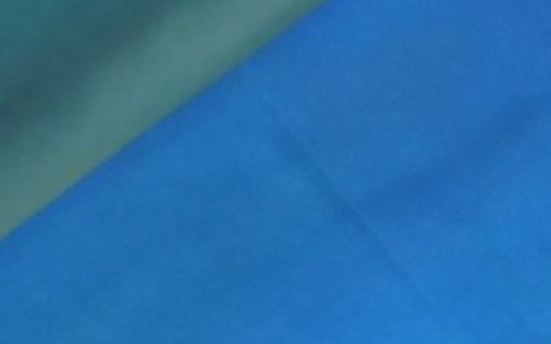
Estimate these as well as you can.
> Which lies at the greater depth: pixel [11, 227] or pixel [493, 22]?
Pixel [493, 22].
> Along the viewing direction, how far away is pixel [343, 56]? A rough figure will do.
Roughly 44 cm from the viewpoint.
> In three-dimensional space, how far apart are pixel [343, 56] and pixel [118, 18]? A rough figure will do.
12 cm
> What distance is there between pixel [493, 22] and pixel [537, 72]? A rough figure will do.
Looks like 3 cm.
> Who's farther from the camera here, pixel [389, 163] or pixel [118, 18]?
Probably pixel [389, 163].
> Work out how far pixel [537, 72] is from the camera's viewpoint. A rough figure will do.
Roughly 44 cm.
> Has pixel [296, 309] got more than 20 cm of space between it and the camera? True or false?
True
